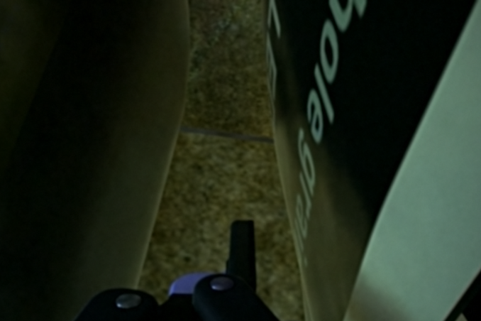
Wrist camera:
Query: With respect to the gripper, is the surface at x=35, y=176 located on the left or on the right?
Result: For the surface at x=35, y=176, it's left.
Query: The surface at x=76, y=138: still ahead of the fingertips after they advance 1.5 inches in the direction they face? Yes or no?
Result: yes
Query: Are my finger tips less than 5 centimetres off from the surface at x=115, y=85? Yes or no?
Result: no
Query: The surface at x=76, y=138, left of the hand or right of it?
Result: left
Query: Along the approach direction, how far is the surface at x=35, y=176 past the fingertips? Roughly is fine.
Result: Roughly 0.03 metres.
